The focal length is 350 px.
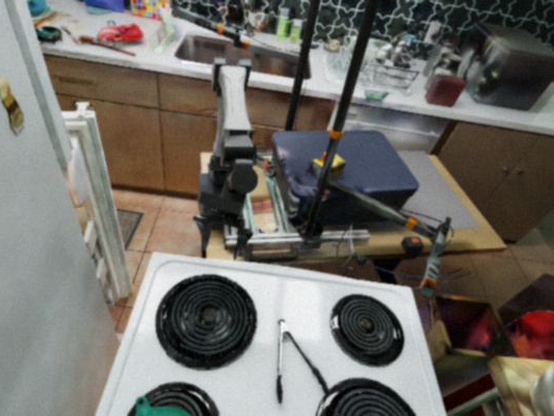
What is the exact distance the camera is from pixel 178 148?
1.99 meters

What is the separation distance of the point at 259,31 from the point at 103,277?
5.530ft

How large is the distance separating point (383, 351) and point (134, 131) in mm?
1683

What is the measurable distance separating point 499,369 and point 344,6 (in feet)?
6.44

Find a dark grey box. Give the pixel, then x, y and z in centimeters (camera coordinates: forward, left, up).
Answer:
(512, 77), at (180.6, -118.9, 65.9)

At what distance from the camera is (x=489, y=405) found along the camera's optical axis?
0.99 metres

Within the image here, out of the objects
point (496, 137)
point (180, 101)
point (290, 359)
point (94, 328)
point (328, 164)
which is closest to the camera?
point (290, 359)

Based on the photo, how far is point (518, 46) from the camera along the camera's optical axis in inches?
70.05

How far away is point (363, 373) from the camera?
2.741 feet

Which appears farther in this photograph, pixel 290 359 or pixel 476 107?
pixel 476 107

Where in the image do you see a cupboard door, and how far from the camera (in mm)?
[538,151], 1967 mm

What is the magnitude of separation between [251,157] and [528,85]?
1.78 m

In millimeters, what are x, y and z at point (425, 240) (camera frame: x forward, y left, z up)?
(1409, -590, -131)

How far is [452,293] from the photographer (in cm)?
215.8

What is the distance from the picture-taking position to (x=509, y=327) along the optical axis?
126.9cm

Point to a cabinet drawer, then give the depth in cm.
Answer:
(102, 80), 171.1 cm

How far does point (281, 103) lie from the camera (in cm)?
179.1

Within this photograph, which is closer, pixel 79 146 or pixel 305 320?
pixel 305 320

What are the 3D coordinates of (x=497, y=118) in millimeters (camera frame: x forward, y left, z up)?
(1844, -1136, 464)

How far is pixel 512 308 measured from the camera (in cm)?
177.8
